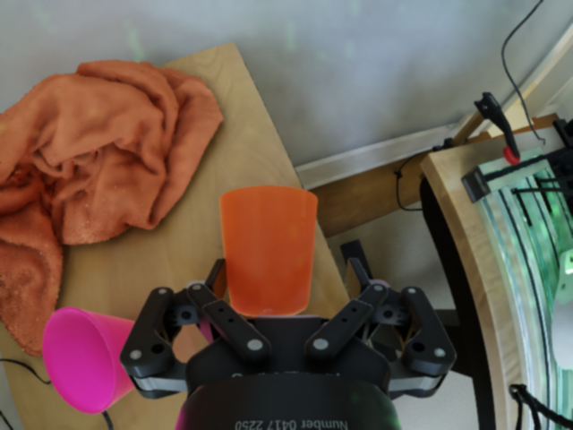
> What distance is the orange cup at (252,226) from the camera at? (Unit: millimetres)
Depth: 163 mm.
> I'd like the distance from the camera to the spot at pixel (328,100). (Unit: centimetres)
63.6 cm from the camera.
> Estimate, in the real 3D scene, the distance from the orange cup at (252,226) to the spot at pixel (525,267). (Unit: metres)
Around 0.315 m, point to point.
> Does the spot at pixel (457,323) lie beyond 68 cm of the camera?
No
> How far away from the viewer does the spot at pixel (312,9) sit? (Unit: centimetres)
Approximately 36.1 cm.
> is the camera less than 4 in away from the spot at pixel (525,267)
No
